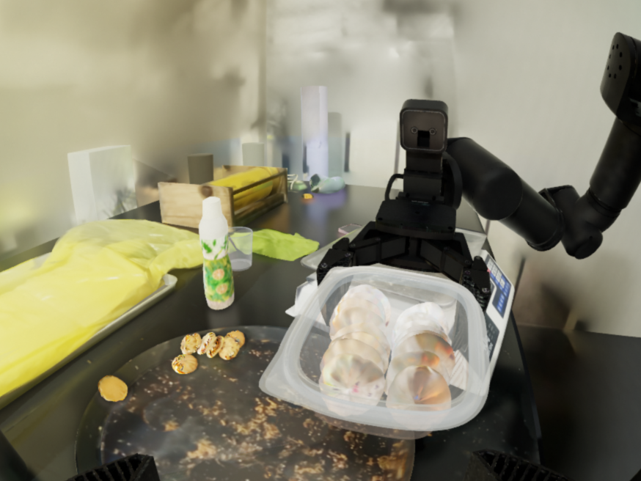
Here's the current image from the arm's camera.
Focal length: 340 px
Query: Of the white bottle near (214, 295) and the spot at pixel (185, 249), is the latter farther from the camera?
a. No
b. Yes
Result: b
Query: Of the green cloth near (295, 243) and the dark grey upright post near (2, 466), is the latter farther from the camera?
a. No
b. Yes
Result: a
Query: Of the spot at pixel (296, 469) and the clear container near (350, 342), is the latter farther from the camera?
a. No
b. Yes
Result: a
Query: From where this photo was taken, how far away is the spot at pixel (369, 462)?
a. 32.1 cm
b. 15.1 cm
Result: a
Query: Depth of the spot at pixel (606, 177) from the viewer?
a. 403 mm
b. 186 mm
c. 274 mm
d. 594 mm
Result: a
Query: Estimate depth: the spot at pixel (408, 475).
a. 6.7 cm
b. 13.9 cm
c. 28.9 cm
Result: c
